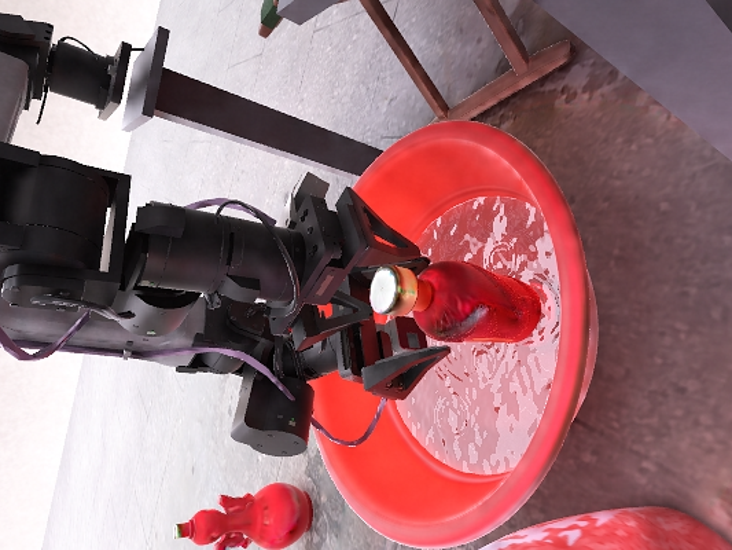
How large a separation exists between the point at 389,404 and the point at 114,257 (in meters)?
0.476

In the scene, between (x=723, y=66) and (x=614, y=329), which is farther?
(x=614, y=329)

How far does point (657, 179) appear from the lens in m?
0.475

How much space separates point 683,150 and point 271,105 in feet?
4.063

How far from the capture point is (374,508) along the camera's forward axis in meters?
0.522

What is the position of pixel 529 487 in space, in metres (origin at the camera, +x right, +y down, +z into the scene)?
(0.128, 0.166, 0.365)

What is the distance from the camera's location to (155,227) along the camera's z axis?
0.299m

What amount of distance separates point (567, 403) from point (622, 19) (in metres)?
0.258

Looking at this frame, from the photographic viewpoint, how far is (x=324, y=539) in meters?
0.869

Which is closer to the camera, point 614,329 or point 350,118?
point 614,329

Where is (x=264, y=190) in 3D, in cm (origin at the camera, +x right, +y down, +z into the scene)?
(-29.2, -24.5, 140.0)

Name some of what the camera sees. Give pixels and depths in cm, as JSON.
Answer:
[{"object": "red gourd bottle", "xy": [284, 512], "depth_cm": 86.7}, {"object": "wooden stool", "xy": [521, 65], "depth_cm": 61.7}]

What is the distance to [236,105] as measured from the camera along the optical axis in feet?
2.276

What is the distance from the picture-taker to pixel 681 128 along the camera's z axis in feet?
1.518

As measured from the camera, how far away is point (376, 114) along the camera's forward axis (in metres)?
0.952

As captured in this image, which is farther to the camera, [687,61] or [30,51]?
[30,51]

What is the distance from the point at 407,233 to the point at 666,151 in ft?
1.126

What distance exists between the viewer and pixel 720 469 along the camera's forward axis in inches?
15.49
